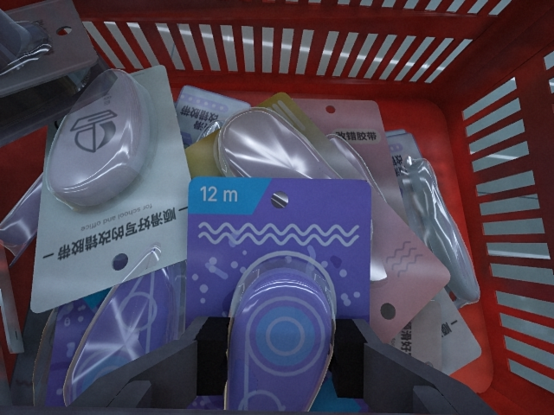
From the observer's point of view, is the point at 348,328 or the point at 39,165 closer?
the point at 348,328

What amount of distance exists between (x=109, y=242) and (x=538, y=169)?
24.5 cm

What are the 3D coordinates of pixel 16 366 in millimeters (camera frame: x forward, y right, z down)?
(128, -164, 100)

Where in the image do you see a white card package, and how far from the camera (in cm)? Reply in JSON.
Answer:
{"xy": [139, 198], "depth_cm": 9.7}

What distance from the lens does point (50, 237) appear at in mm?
93

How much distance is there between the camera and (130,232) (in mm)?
91

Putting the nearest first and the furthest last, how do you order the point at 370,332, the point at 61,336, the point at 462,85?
the point at 370,332 → the point at 61,336 → the point at 462,85

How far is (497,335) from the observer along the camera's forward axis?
0.148 m

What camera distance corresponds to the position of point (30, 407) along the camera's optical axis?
0.034 m

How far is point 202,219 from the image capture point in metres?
0.084

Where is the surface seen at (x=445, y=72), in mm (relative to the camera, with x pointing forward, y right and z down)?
(165, 136, -109)

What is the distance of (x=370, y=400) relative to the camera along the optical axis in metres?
0.062

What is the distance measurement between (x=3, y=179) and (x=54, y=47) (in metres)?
0.126

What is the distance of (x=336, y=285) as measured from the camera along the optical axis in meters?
0.083

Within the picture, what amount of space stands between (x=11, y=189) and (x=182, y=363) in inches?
7.83

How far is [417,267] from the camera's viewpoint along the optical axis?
9.8 centimetres

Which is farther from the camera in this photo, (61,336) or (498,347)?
(498,347)

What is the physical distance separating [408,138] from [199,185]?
167 mm
